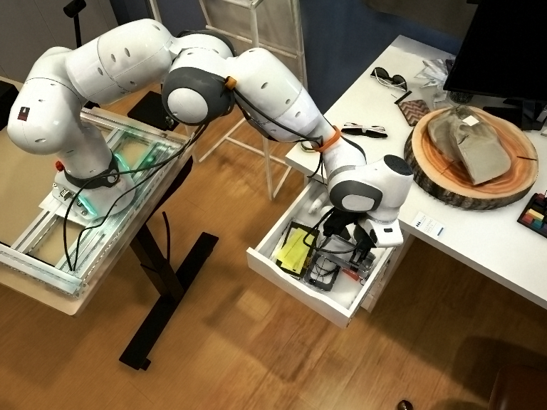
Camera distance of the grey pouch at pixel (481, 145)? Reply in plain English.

It's about 1.10 m away.

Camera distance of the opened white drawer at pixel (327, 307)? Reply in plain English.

It's about 1.05 m away.

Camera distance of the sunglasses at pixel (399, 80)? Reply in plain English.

It's about 1.38 m away.

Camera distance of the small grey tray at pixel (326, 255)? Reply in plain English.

It's about 1.13 m away.

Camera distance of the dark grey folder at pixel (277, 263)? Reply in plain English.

It's about 1.18 m away.

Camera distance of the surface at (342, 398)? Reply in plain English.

It's about 1.55 m away.

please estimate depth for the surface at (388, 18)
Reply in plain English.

Around 1.57 m.

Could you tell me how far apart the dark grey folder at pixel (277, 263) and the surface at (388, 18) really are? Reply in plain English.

I get 1.06 m.

